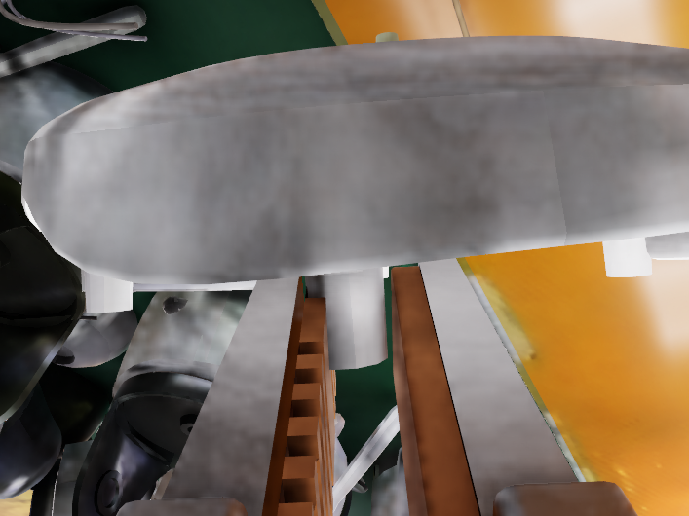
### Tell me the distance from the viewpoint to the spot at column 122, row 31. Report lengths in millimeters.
261

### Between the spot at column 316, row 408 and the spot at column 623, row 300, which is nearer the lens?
spot at column 316, row 408

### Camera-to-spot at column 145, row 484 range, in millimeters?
383

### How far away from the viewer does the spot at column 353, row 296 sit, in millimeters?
61

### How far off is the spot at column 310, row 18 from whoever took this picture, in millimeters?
259

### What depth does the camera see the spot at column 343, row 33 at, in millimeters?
248

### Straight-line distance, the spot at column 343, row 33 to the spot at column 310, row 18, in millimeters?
20

